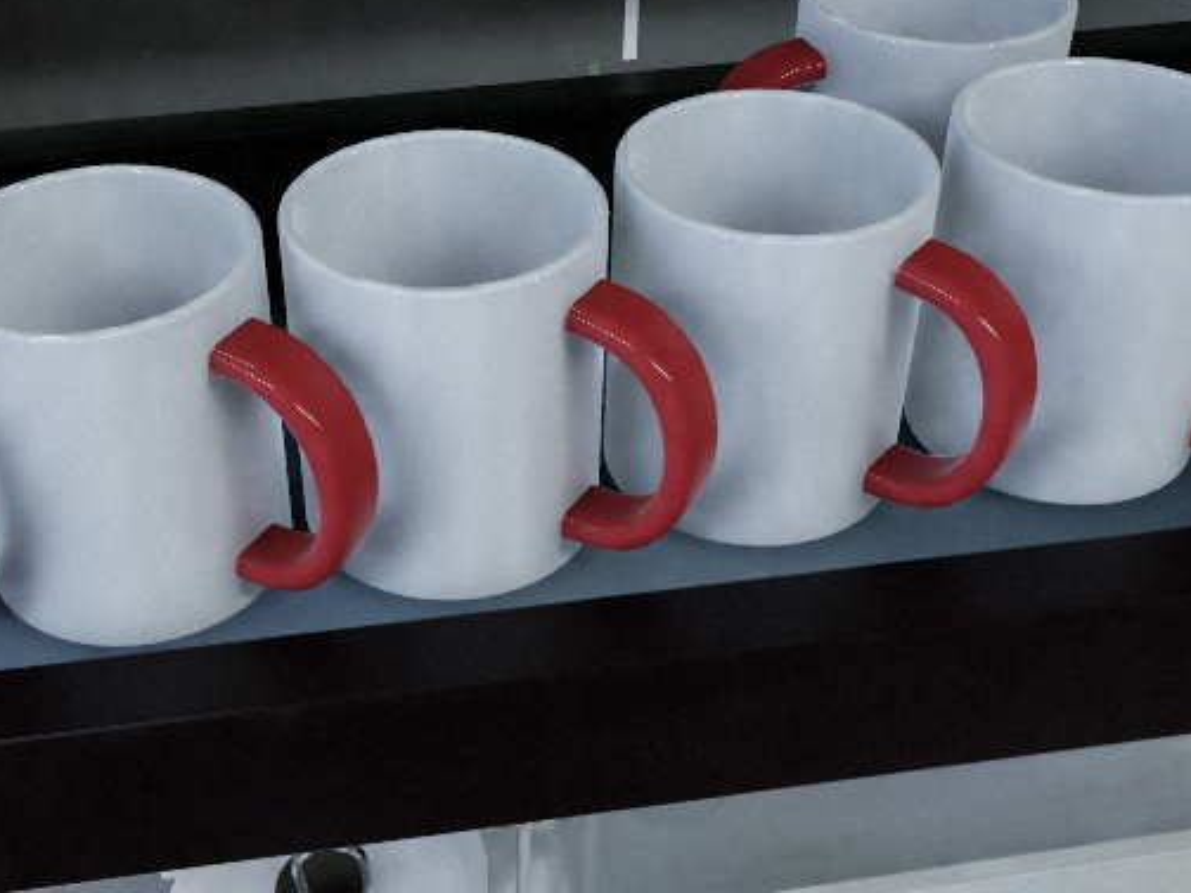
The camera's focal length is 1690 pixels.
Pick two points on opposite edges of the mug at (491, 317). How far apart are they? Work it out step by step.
True size ≈ 12.1 cm
Edges: (450, 130), (548, 575)
Apparent size = √((548 − 450)² + (575 − 130)²) = 456 px
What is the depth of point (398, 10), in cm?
66.1
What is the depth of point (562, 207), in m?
0.442
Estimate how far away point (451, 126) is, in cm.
66.0
